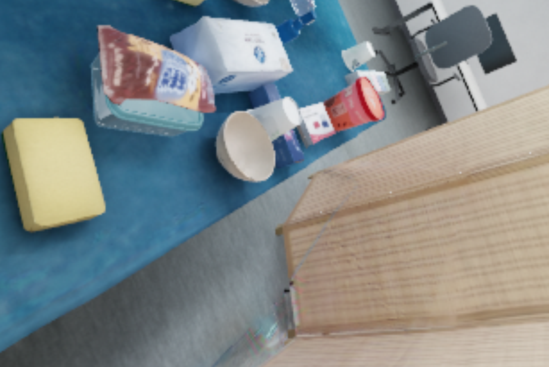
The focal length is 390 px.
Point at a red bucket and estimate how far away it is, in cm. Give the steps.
Location: (353, 110)
Opposite edges: (339, 93), (353, 126)
Apparent size = sqrt((353 - 339)^2 + (126 - 93)^2) = 36 px
Real size ≈ 9.2 cm
Depth = focal length * real size / apparent size = 390 * 9.2 / 36 = 99.7 cm
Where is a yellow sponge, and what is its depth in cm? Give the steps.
Location: (47, 201)
Opposite edges: (39, 118), (66, 223)
Apparent size = sqrt((66 - 39)^2 + (223 - 118)^2) = 108 px
Real size ≈ 11.1 cm
Depth = focal length * real size / apparent size = 390 * 11.1 / 108 = 40.1 cm
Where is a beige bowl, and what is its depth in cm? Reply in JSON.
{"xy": [240, 147], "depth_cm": 67.9}
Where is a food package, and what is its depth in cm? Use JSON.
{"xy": [135, 77], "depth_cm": 46.1}
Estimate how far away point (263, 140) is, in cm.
68.3
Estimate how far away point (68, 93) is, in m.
0.469
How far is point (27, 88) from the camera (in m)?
0.433
